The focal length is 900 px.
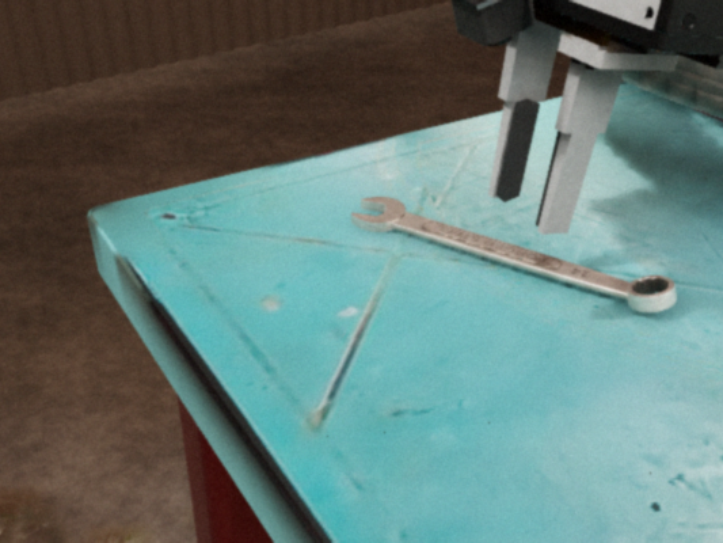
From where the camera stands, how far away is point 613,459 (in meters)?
0.338

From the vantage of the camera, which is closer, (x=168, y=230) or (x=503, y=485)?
(x=503, y=485)

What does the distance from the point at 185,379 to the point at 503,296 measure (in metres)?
0.153

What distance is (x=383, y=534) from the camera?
12.22 inches

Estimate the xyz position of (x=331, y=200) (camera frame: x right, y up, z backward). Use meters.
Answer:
(-0.017, 0.040, -0.512)

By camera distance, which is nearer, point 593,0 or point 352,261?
point 593,0

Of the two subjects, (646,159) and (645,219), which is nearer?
(645,219)

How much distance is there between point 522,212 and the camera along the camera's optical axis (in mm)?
496

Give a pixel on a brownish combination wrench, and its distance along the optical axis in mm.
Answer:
[415,226], 474 mm

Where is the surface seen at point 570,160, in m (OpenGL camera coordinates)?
(0.086, 0.045, -0.370)

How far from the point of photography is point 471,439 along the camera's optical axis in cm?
34.8

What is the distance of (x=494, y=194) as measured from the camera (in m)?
0.417

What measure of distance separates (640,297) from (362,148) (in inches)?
8.77

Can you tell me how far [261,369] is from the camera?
0.386 meters

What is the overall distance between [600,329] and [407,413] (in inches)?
4.10

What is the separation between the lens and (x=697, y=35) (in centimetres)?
30.0

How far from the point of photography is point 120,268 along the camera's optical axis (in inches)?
18.28

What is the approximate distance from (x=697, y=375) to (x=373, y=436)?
0.141 m
